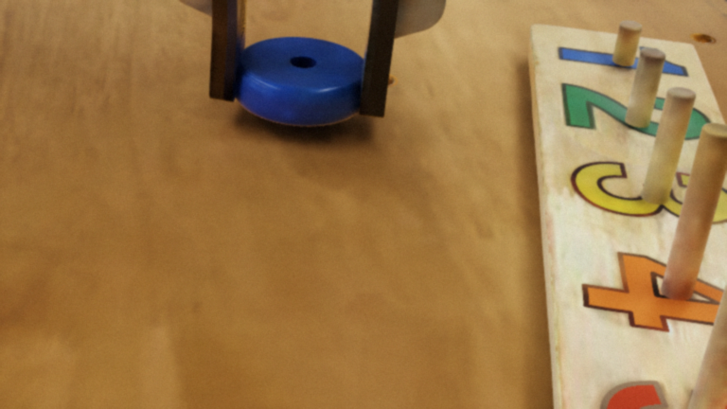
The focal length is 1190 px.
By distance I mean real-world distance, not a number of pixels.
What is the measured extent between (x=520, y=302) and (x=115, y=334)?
0.297ft

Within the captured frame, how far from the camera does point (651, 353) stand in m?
0.240

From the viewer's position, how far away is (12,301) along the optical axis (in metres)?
0.252

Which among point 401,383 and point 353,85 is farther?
point 353,85

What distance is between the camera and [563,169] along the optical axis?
0.994 ft

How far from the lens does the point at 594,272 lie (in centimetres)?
26.3

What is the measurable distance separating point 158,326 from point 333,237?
5.4 centimetres

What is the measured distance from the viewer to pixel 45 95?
33.5cm

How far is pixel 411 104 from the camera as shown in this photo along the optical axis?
35.4 centimetres

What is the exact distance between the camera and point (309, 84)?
1.043 ft

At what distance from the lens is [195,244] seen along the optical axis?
278mm

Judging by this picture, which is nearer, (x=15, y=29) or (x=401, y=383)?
(x=401, y=383)

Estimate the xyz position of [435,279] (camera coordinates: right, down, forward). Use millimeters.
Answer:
(17, 17, 276)

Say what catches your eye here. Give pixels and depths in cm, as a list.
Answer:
- blue disk (297, 96): 31.5 cm

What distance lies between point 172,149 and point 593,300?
12.2 centimetres

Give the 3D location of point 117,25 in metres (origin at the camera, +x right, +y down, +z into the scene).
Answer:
(-0.079, -0.057, 0.381)

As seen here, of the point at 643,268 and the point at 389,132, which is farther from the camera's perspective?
the point at 389,132

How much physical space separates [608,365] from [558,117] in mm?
109
